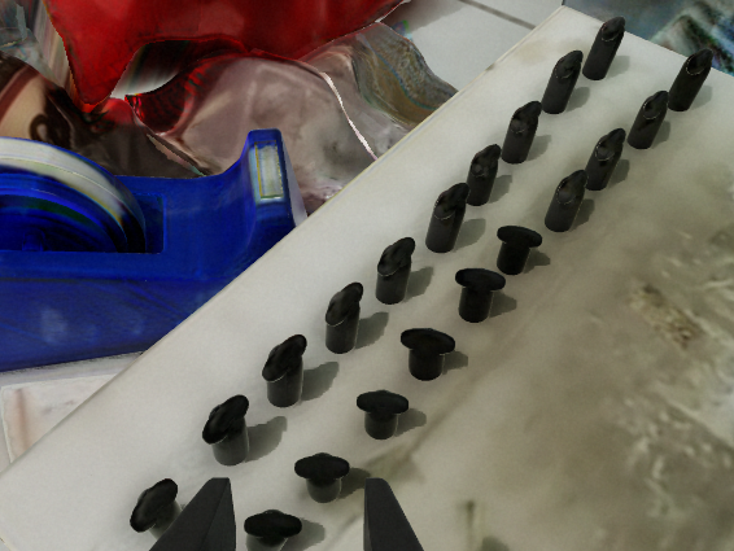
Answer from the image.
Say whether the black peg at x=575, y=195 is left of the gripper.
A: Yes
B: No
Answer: B
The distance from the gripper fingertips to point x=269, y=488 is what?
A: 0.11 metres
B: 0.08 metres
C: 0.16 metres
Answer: B
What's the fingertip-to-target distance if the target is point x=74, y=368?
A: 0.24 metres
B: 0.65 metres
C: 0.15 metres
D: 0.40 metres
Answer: A
